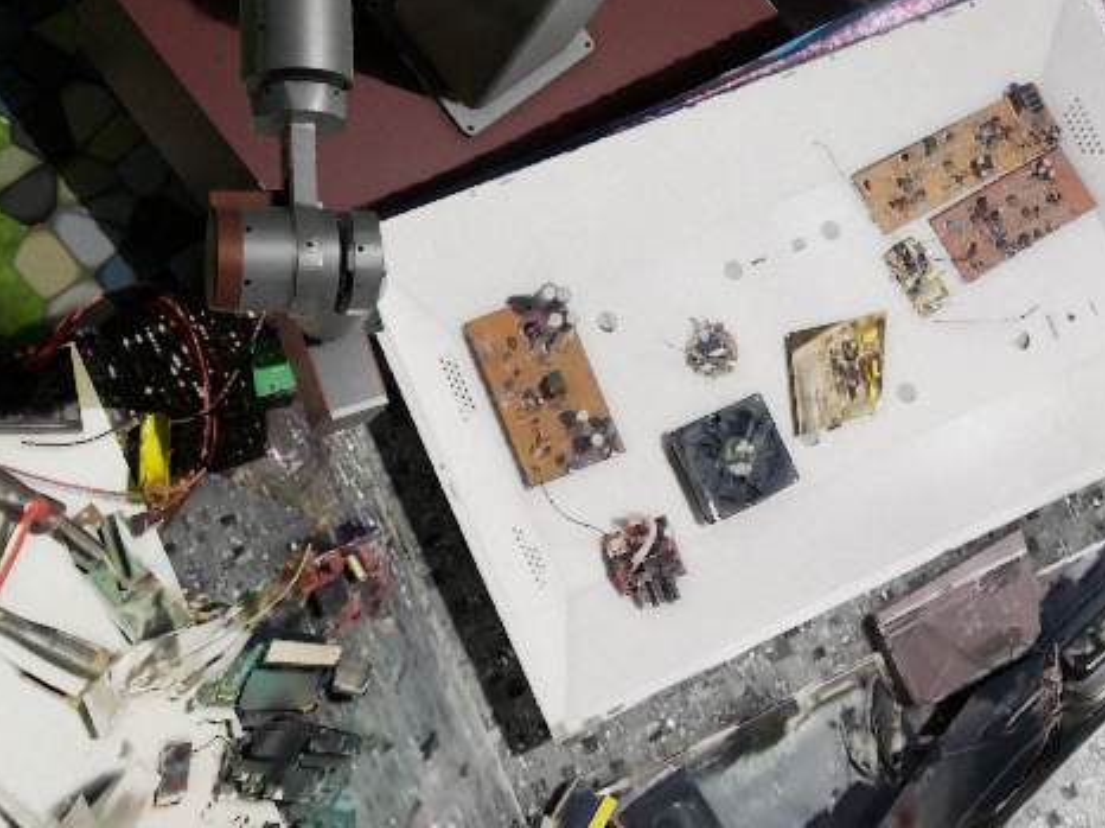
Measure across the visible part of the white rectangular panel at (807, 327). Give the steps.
True span ~ 41.9 cm
Endpoints: (699, 102), (922, 564)
Apparent span = sqrt((922 - 699)**2 + (564 - 102)**2) = 513 px
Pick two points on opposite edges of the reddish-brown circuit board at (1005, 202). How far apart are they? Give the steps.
True span ~ 6.5 cm
Endpoints: (992, 180), (1031, 244)
Apparent span = sqrt((1031 - 992)**2 + (244 - 180)**2) = 75 px
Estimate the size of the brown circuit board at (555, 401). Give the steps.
True span ~ 14.3 cm
Endpoints: (516, 304), (582, 469)
Apparent span = sqrt((582 - 516)**2 + (469 - 304)**2) = 178 px
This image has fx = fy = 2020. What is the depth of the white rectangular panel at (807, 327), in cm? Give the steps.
Depth = focal length * true span / apparent span = 2020 * 41.9 / 513 = 165.0 cm
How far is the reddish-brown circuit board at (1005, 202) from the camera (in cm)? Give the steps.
Depth = focal length * true span / apparent span = 2020 * 6.5 / 75 = 175.1 cm
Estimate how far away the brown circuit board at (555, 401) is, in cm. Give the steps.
Depth = focal length * true span / apparent span = 2020 * 14.3 / 178 = 162.3 cm
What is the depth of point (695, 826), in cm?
157.2
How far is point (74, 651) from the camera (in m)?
1.477
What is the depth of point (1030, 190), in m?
1.787
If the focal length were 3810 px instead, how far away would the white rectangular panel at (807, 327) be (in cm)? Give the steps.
Depth = focal length * true span / apparent span = 3810 * 41.9 / 513 = 311.2 cm
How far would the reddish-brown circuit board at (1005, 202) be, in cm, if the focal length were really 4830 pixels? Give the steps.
Depth = focal length * true span / apparent span = 4830 * 6.5 / 75 = 418.6 cm
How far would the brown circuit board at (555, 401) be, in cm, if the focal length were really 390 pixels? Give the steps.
Depth = focal length * true span / apparent span = 390 * 14.3 / 178 = 31.3 cm
